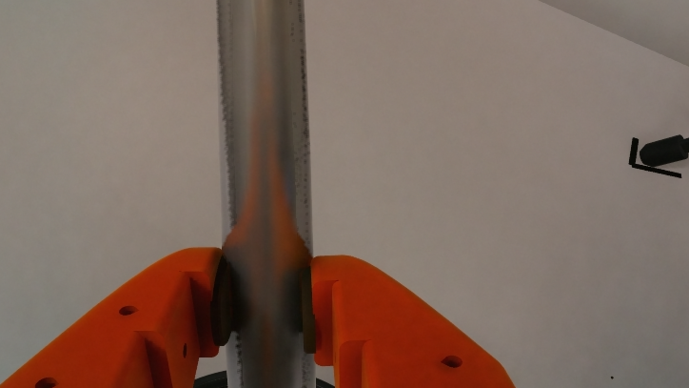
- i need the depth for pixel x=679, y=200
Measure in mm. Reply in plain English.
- 379 millimeters, roughly.
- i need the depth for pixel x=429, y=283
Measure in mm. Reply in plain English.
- 331 millimeters, roughly.
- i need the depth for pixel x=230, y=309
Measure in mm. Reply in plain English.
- 72 millimeters, roughly.
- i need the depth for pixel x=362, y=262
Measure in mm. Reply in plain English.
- 68 millimeters, roughly.
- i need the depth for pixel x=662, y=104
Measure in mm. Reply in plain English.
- 433 millimeters, roughly.
